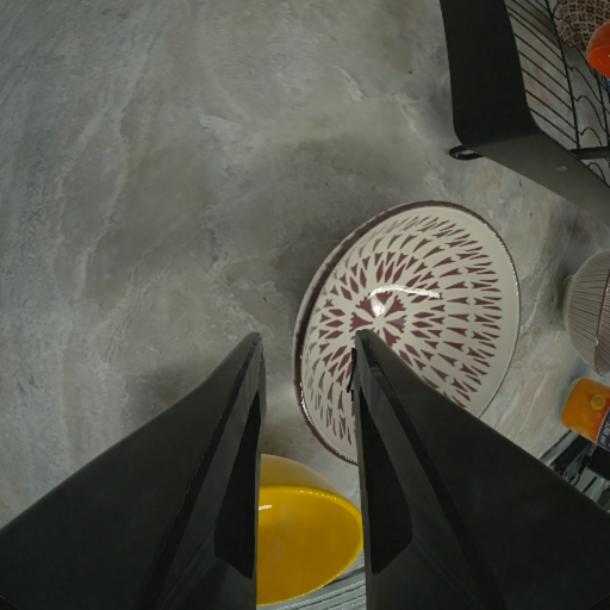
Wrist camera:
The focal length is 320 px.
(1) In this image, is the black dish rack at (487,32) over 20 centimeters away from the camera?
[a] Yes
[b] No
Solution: [b]
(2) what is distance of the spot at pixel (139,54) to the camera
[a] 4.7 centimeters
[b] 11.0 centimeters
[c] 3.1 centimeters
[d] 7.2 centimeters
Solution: [b]
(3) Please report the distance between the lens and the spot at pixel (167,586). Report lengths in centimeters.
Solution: 1.7 centimeters.
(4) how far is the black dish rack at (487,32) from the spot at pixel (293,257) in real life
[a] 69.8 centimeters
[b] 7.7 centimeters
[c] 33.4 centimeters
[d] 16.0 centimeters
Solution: [d]
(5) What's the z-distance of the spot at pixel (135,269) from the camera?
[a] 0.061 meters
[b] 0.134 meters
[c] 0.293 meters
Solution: [b]
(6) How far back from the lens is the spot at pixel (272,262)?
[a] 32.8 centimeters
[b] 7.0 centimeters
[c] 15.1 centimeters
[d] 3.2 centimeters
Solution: [c]
